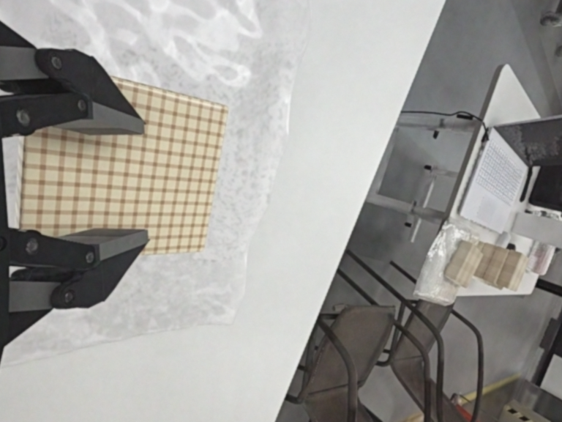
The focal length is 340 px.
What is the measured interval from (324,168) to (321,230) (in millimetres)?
69

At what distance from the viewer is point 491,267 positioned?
89.1cm

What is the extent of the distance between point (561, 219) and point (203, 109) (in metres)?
1.672

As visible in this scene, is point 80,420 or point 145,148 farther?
point 80,420

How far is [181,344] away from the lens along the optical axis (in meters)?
0.291

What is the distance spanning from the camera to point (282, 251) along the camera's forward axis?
0.336m

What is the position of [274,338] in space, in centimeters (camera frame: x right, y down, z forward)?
(-0.7, 13.9, 36.7)

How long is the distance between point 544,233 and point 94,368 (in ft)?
4.192

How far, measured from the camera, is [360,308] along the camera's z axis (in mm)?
1173

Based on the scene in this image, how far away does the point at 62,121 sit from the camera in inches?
4.15

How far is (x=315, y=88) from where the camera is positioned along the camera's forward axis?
304 millimetres

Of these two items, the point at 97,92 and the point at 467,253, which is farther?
the point at 467,253

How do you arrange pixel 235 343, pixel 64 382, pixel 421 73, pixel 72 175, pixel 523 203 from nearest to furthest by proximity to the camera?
pixel 72 175 → pixel 64 382 → pixel 235 343 → pixel 523 203 → pixel 421 73

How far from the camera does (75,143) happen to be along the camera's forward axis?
0.170 m

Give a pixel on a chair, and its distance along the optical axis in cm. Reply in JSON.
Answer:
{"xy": [358, 331], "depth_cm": 120.9}

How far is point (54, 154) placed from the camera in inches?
6.54

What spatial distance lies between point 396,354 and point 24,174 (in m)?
1.635

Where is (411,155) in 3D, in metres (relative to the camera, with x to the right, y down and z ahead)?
(0.740, -0.312, 1.885)
